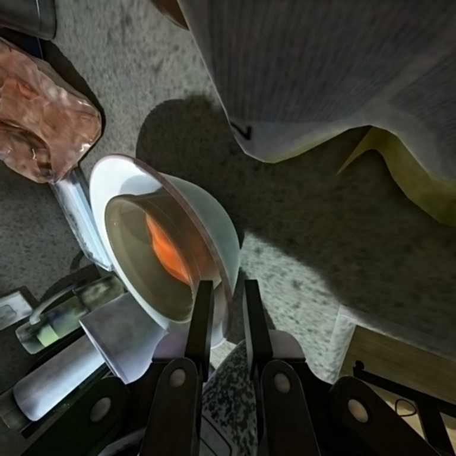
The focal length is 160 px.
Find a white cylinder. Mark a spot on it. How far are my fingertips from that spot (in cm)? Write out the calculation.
Where the fingertips would meet: pixel (228, 293), depth ≈ 9.4 cm
White cylinder: pixel (63, 371), depth ≈ 28.9 cm
Ahead = object depth − fingertip depth = 28.9 − 9.4 = 19.5 cm
Right of the fingertips ≈ -29.6 cm
Down from the fingertips ≈ 22.2 cm
Total distance = √(ahead² + right² + down²) = √(19.5² + (-29.6)² + 22.2²) = 41.8 cm
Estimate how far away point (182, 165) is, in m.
0.149
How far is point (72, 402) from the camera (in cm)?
44.3
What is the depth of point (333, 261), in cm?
10.6
